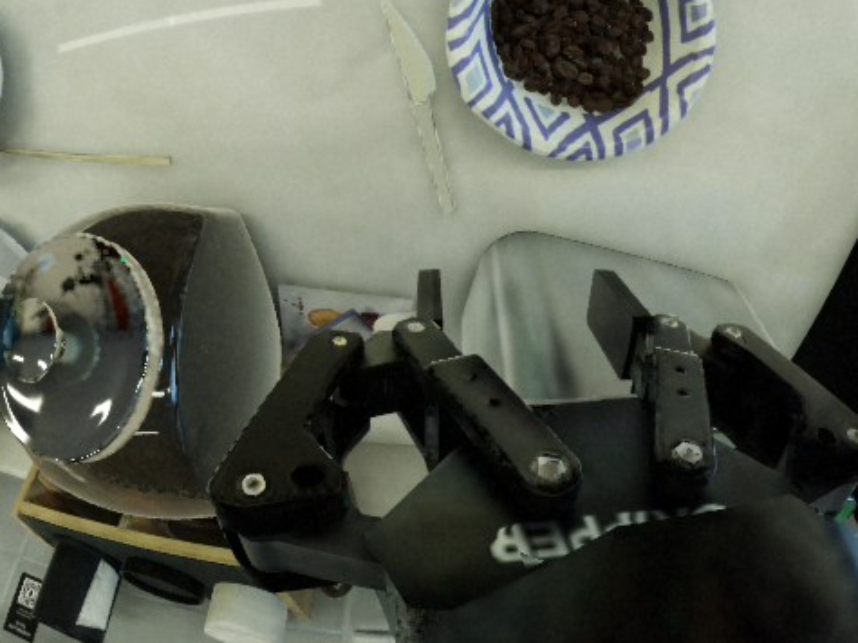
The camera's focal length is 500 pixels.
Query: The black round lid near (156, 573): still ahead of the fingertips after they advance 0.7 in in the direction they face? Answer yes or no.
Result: yes
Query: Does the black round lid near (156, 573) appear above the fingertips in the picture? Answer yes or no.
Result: No.
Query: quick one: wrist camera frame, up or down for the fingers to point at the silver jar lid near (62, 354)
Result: To face the silver jar lid near (62, 354) head-on, the arm should shift in its camera frame down.
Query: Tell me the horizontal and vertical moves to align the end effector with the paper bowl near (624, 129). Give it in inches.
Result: To center the paper bowl near (624, 129) on the tool axis, the gripper moves 3.5 in right and 1.8 in up.
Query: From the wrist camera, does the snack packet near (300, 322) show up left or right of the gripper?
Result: Aligning the TCP with the snack packet requires a shift to the left.
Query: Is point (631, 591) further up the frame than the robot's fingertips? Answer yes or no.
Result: No.
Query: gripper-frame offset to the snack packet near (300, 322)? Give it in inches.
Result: In the end effector's own frame, reaching the snack packet near (300, 322) takes a move of 5.2 in left, 4.8 in down and 8.0 in forward.
